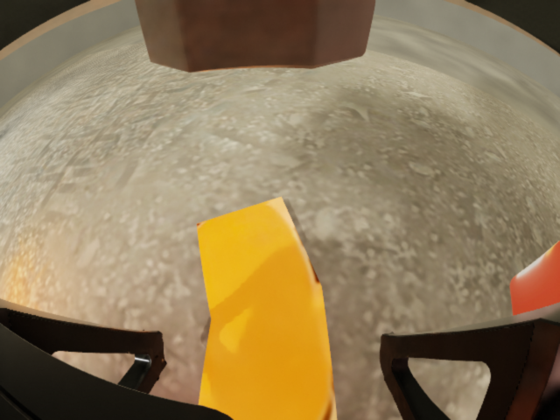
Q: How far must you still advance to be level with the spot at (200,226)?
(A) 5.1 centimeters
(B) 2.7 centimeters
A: (A) 5.1 centimeters
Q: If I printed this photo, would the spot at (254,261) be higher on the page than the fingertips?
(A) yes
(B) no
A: (A) yes
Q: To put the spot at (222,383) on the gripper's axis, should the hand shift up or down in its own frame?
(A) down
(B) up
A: (A) down
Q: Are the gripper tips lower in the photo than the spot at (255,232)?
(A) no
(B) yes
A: (B) yes
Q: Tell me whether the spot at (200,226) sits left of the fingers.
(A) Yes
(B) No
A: (A) Yes
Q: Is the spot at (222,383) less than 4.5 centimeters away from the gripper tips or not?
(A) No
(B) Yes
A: (B) Yes
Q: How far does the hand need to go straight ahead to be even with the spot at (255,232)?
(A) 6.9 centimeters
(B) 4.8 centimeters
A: (B) 4.8 centimeters
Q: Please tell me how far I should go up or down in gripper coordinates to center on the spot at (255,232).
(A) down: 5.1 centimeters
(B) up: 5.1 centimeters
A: (B) up: 5.1 centimeters
